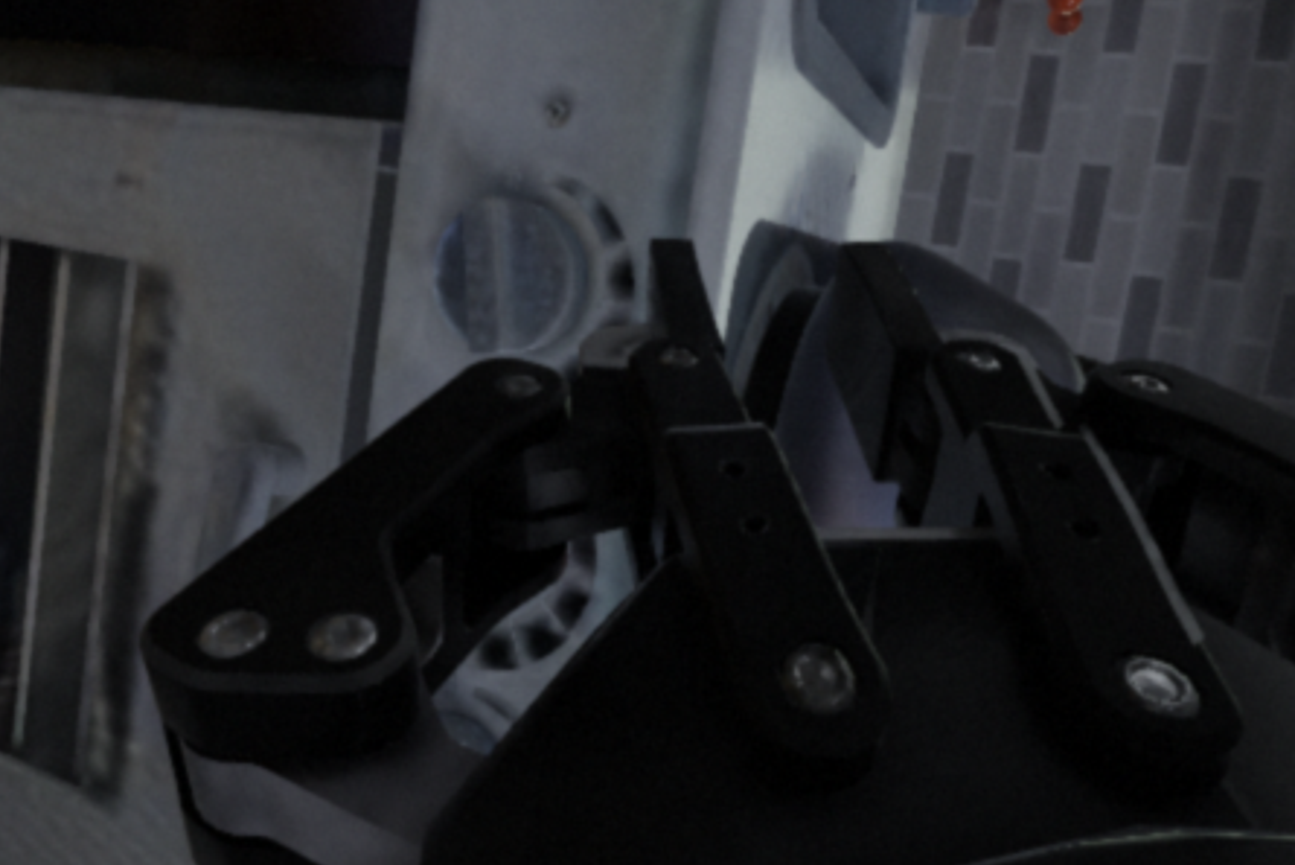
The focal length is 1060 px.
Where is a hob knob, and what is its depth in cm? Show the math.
Pixel: (525, 257)
Edges: (510, 198), (510, 352)
Size in the image = 352 - 198 = 154 px
Real size ~ 3.9 cm
Depth = focal length * real size / size in the image = 1060 * 3.9 / 154 = 26.8 cm
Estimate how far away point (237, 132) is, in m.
0.324
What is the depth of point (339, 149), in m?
0.309
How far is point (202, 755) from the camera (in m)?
0.086
